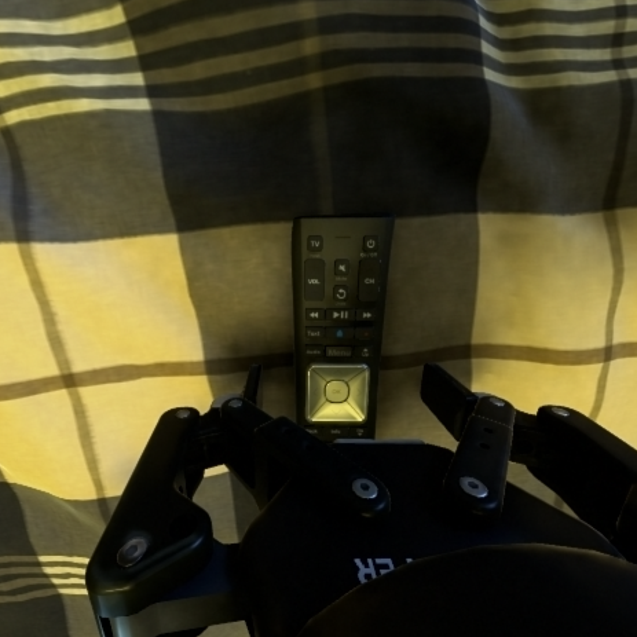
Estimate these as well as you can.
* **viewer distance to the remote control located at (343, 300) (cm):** 14.7
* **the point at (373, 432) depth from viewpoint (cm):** 16.9
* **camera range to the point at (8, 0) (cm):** 10.8
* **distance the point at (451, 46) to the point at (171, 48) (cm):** 12.3
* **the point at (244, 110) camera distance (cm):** 13.8
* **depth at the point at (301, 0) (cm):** 11.8
